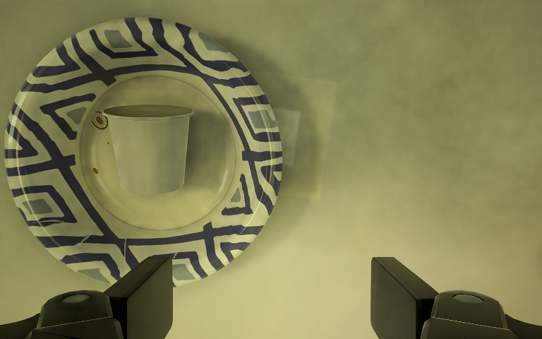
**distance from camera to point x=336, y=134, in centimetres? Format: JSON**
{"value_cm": 26.2}

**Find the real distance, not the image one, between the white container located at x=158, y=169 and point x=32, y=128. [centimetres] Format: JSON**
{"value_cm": 7.2}

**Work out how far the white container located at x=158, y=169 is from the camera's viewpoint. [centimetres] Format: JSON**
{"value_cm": 21.5}

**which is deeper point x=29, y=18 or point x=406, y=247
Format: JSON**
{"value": "point x=406, y=247"}

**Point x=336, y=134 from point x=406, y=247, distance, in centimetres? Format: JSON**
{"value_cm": 9.5}

